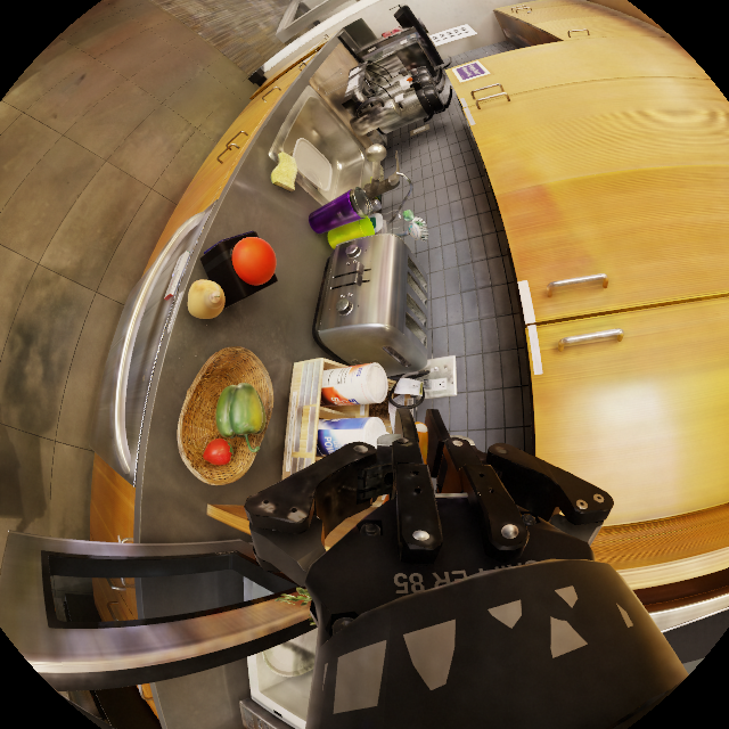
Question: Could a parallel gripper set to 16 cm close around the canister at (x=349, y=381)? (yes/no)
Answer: yes

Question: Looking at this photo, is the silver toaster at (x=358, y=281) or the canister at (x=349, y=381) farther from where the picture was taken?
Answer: the silver toaster

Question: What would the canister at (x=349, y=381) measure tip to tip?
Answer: around 12.7 cm

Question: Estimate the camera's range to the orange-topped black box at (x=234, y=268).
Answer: around 46.3 cm

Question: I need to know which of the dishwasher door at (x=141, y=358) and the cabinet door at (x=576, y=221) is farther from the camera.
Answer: the dishwasher door

